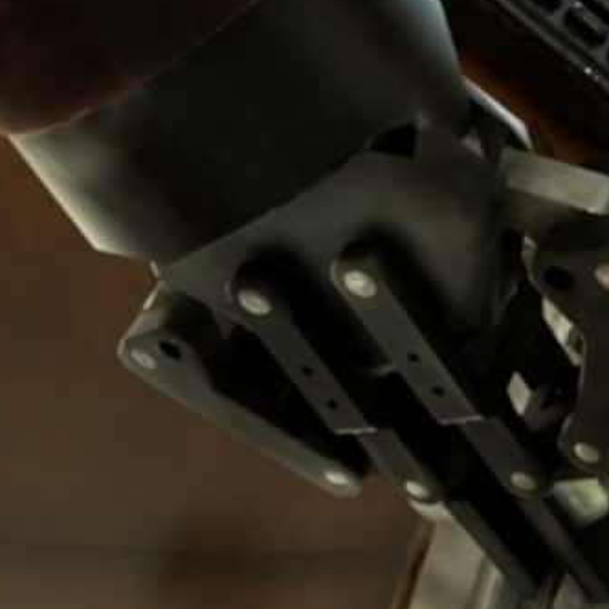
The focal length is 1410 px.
So is the spot at pixel (8, 118) further from the camera than 0.48 meters, would you say?
1: No 2: Yes
1: No
For the spot at pixel (514, 43) and the spot at pixel (33, 142), whose distance to the camera is larger?
1: the spot at pixel (33, 142) 2: the spot at pixel (514, 43)
2: the spot at pixel (514, 43)
What's the distance to the spot at pixel (283, 358) from the camera position?
1: 0.152 meters 2: 0.482 meters 3: 0.085 meters 4: 0.270 meters
4: 0.270 meters
How far into the scene is the spot at pixel (354, 347), counting from the camera?
1: 0.270 meters 2: 0.175 meters
1: 0.270 meters
Length of the straight line joining the spot at pixel (354, 347) and the spot at pixel (33, 142)?
1: 0.043 meters 2: 0.075 meters
2: 0.075 meters
From this vantage point, how far off is the spot at pixel (294, 413)?
1: 0.307 meters 2: 0.148 meters 3: 0.639 meters 4: 1.327 meters
1: 0.307 meters
Quick one: depth of the spot at pixel (239, 288)?
1: 0.261 meters 2: 0.490 meters
1: 0.261 meters
